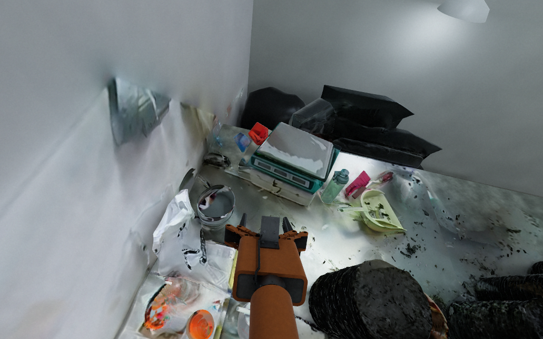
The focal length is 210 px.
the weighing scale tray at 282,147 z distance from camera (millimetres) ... 1007
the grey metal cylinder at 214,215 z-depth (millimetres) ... 900
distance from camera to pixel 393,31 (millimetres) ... 1465
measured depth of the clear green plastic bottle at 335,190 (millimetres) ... 1030
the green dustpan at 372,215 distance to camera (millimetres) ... 1136
